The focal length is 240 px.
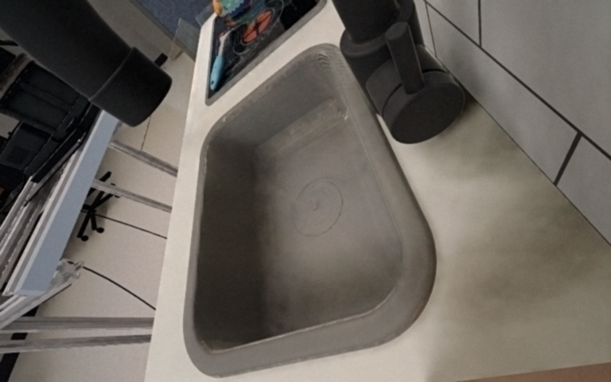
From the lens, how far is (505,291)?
0.300 ft

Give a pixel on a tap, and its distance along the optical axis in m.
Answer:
(422, 111), 0.103 m

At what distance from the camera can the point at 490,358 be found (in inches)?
3.42

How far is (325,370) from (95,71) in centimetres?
14.9

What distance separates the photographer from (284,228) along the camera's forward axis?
0.255 metres

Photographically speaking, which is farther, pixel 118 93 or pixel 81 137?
pixel 81 137

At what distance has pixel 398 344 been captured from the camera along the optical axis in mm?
104

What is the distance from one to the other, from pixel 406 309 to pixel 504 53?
102 mm

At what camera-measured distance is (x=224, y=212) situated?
0.797 feet

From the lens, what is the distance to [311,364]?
4.74 inches

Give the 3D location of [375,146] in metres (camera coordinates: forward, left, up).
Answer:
(0.143, -0.041, 0.026)

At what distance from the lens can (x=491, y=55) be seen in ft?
0.303

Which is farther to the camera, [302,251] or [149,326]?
[149,326]

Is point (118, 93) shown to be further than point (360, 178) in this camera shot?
No

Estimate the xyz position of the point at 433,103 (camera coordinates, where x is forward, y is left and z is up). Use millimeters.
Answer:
(101, -53, 36)

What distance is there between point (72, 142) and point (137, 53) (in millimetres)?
440

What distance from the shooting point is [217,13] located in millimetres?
434

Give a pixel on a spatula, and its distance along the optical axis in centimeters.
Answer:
(217, 63), 32.8 centimeters

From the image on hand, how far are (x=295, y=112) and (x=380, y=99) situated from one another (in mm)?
182
